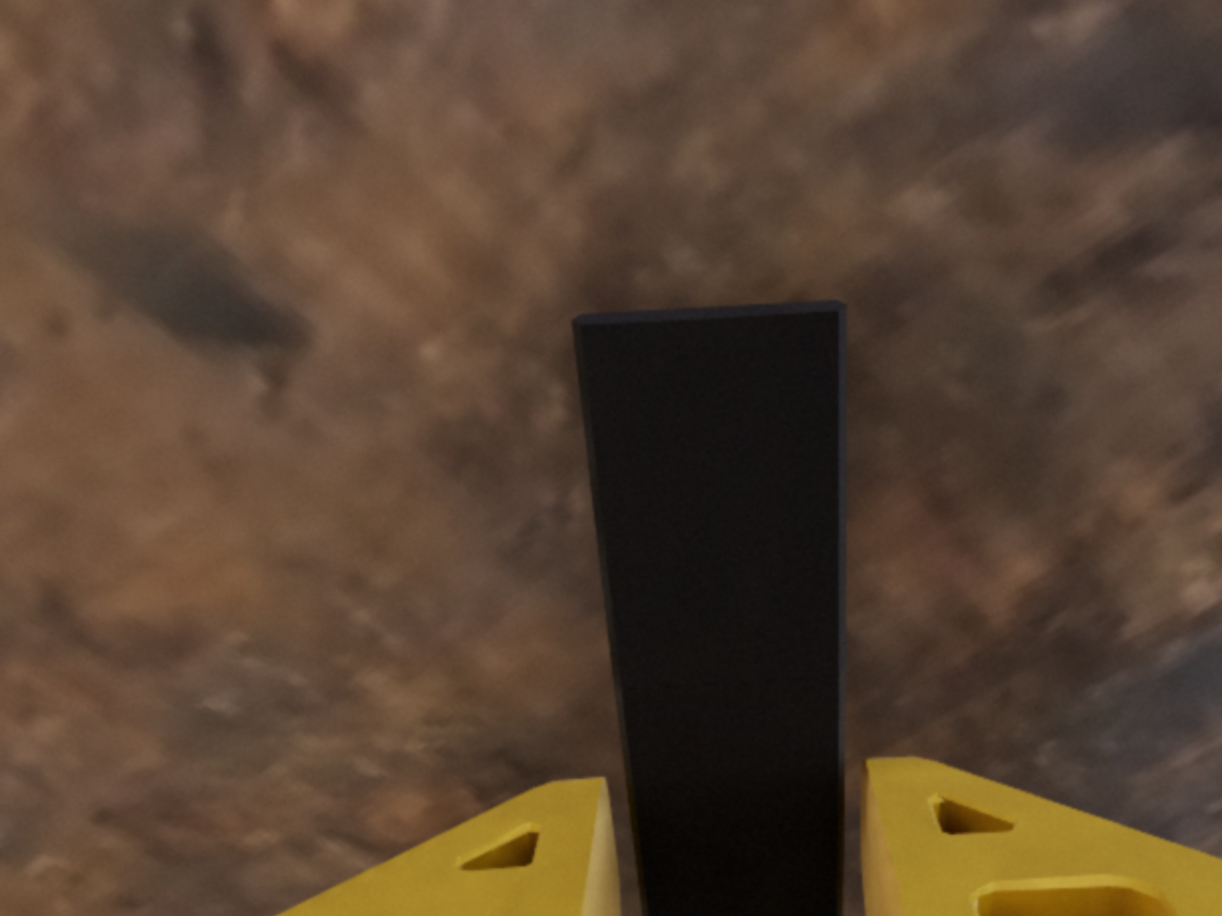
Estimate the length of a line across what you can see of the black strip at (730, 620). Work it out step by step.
Physical size ≈ 1.6 cm
Edges: (606, 620), (846, 620)
Size in the image = 846 - 606 = 240 px
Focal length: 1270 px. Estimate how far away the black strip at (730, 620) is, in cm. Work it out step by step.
Distance from the camera = focal length × physical size / size in the image = 1270 × 1.6 / 240 = 8.5 cm
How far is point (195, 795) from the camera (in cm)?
12.0
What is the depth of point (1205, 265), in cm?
9.7
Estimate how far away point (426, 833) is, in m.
0.126
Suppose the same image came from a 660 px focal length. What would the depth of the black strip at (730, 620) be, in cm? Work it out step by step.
Distance from the camera = focal length × physical size / size in the image = 660 × 1.6 / 240 = 4.4 cm
